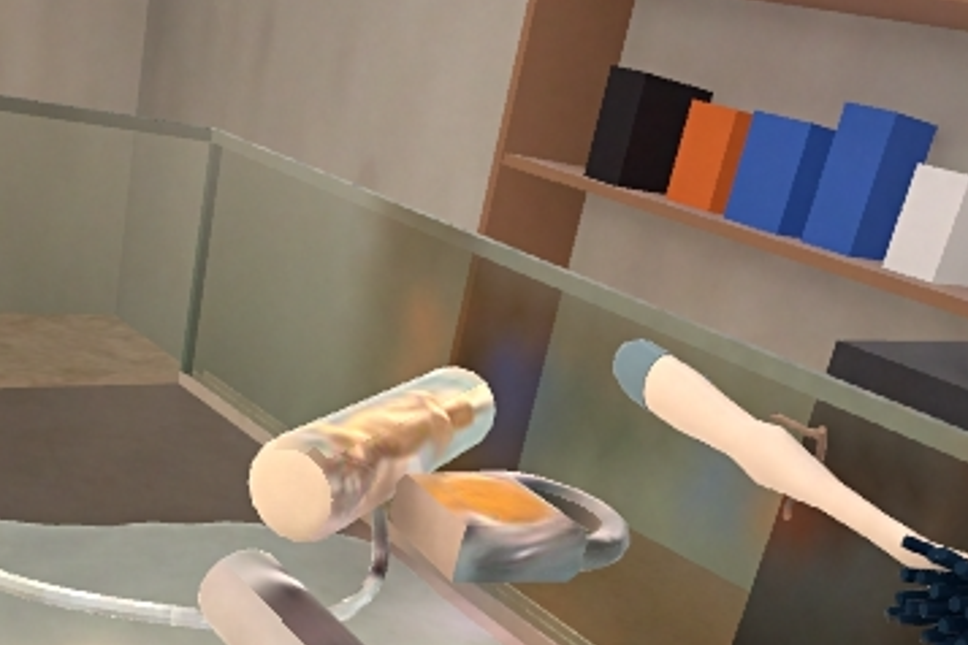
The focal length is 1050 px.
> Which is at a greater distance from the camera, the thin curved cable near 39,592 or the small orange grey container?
small orange grey container
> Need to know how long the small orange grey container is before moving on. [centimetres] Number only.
3.6
